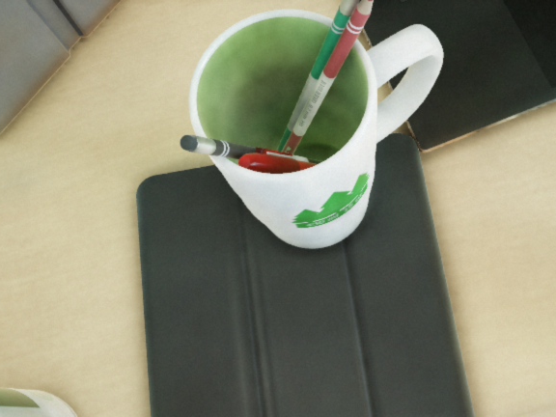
Query: Depth estimate for the red pencil seen at x=305, y=122, please. Use inches.
Result: Roughly 14.3 inches.
Query: Depth estimate for the white mug seen at x=327, y=206, please. Use inches.
Result: Roughly 13.3 inches.
Query: Depth estimate for point x=188, y=145, please. Use inches.
Result: Roughly 10.4 inches.
Query: Depth estimate for the writing utensil seen at x=240, y=150, please. Use inches.
Result: Roughly 11.9 inches.
Query: Depth estimate for point x=305, y=167, please. Use inches.
Result: Roughly 13.8 inches.
Query: Depth estimate for point x=122, y=343, please. Use inches.
Result: Roughly 17.7 inches.
Query: i need the depth for point x=393, y=122
Use inches.
Result: It's about 15.3 inches away.
